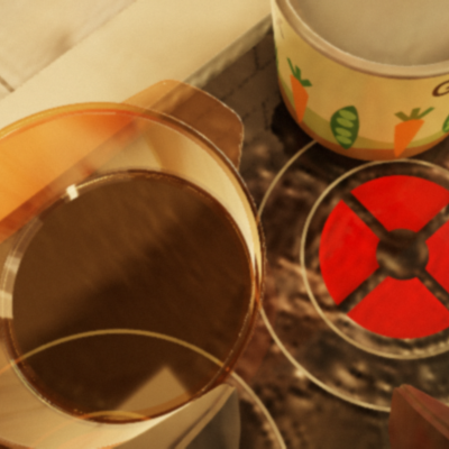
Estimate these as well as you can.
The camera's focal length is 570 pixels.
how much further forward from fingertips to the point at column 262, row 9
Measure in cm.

14.5 centimeters.

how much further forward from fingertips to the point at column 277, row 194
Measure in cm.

8.9 centimeters.

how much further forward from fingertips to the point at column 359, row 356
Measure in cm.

5.1 centimeters.

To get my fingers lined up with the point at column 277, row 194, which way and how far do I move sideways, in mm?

Left 10 millimeters.

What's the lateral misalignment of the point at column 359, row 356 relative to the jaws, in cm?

Right 1.4 centimeters.

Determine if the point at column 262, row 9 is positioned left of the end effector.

Yes.

